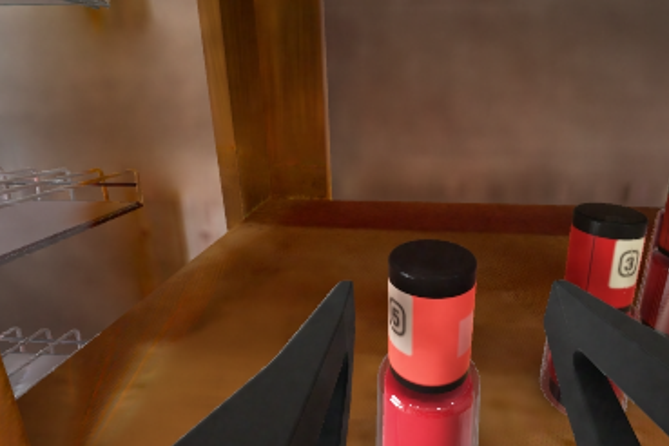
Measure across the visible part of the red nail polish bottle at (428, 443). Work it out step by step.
Physical size ~ 2.7 cm
Opposite edges: (377, 442), (478, 445)
Size in pixels = sqrt((478 - 377)**2 + (445 - 442)**2) = 101 px
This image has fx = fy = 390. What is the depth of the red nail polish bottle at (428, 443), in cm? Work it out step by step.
Distance from the camera = focal length * physical size / size in pixels = 390 * 2.7 / 101 = 10.4 cm
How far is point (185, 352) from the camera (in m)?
0.17
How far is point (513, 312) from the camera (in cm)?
20.0
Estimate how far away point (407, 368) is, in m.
0.10
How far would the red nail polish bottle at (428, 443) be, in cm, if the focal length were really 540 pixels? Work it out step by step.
Distance from the camera = focal length * physical size / size in pixels = 540 * 2.7 / 101 = 14.4 cm
